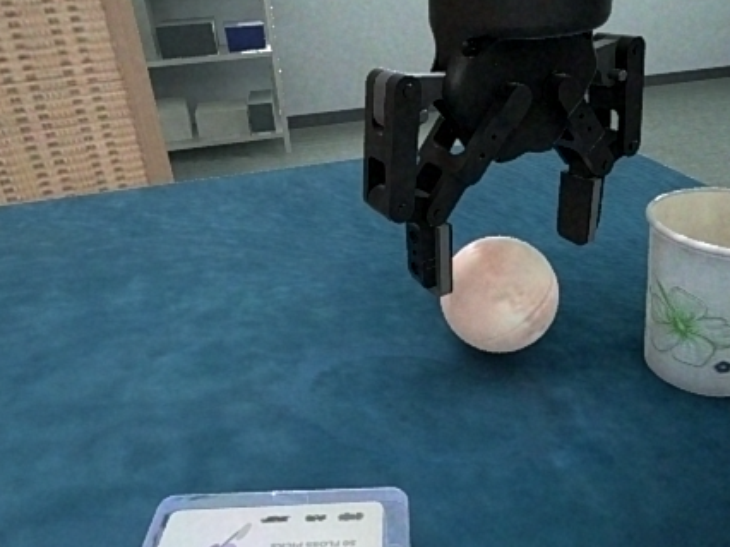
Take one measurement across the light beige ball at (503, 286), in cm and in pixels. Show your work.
Actual span ≈ 5.9 cm
Endpoints: (484, 349), (518, 240)
Span in pixels = √((518 - 484)² + (349 - 240)²) = 114 px
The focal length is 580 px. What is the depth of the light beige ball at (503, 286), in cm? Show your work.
Distance from the camera = focal length × actual span / span in pixels = 580 × 5.9 / 114 = 30.0 cm
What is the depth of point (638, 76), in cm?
27.7
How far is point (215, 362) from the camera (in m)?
0.322
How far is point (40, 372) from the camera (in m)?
0.322
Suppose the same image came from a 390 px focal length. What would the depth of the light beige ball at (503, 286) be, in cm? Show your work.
Distance from the camera = focal length × actual span / span in pixels = 390 × 5.9 / 114 = 20.2 cm
